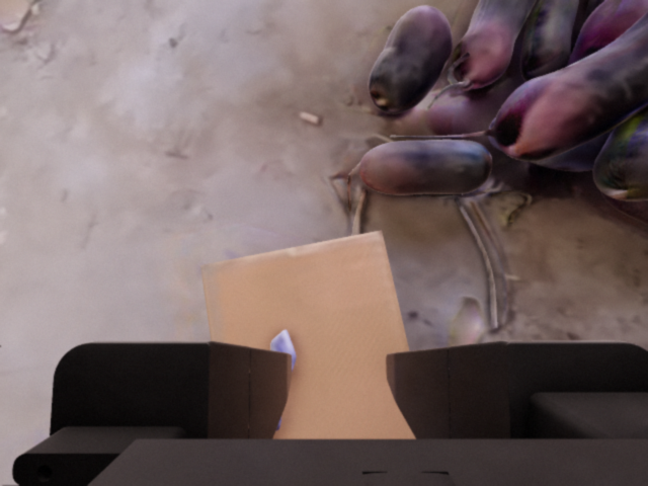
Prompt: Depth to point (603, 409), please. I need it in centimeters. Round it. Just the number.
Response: 4

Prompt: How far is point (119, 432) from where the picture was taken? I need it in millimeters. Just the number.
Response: 48

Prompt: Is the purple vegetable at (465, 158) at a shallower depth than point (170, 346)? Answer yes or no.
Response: No

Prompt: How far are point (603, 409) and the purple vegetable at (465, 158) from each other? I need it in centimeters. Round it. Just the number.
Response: 30

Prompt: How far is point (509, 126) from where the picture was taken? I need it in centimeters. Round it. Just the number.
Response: 27

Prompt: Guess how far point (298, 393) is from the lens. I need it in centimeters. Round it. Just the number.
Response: 18

